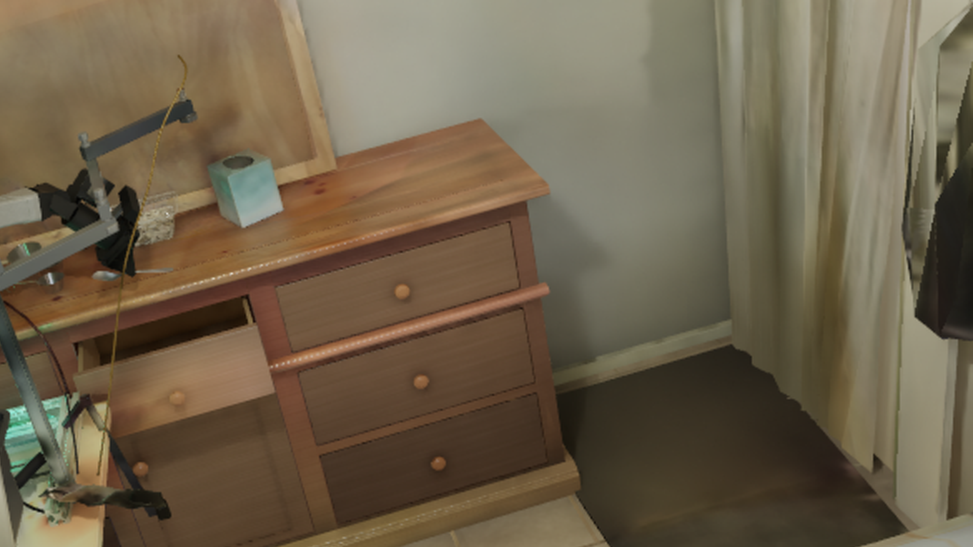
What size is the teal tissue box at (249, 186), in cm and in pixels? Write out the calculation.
Actual size ≈ 14.7 cm
Endpoints: (216, 196), (275, 180)
Size in pixels = √((275 - 216)² + (196 - 180)²) = 61 px
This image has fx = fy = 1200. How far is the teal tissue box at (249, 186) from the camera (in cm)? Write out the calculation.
Distance = focal length × actual size / size in pixels = 1200 × 14.7 / 61 = 289.2 cm
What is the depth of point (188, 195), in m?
2.891
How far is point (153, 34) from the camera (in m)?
2.736
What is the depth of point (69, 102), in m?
2.764
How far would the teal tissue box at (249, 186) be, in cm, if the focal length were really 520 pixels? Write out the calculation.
Distance = focal length × actual size / size in pixels = 520 × 14.7 / 61 = 125.3 cm
